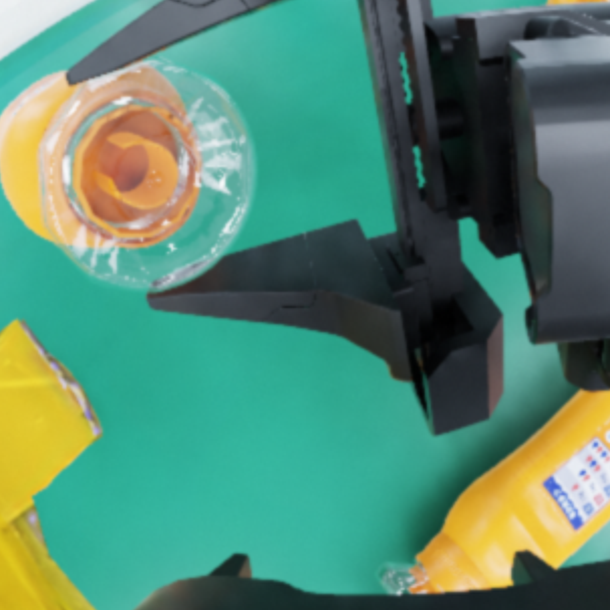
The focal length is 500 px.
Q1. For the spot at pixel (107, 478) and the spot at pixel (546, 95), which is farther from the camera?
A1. the spot at pixel (107, 478)

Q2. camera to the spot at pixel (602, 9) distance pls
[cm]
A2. around 10.1 cm

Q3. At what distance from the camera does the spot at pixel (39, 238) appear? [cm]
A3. around 40.1 cm

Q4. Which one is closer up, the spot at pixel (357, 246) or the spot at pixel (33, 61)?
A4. the spot at pixel (357, 246)

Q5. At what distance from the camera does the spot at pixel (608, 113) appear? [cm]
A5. around 5.1 cm

